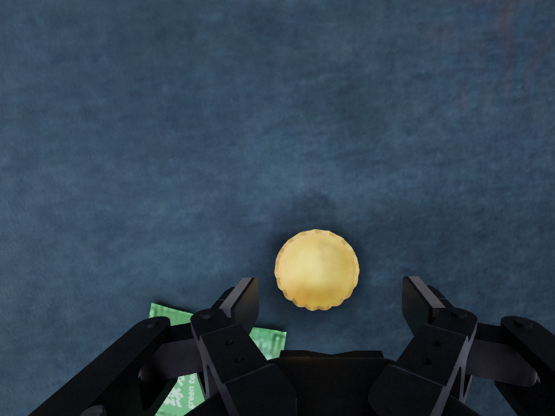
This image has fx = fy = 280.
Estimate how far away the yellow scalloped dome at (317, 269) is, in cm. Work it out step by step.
True size ~ 4.7 cm
Edges: (275, 269), (358, 269)
Size in the image = 358 - 275 = 83 px
Distance from the camera = focal length * true size / size in the image = 280 * 4.7 / 83 = 15.9 cm
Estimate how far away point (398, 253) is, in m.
0.17
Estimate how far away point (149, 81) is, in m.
0.16
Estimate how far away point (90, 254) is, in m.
0.18
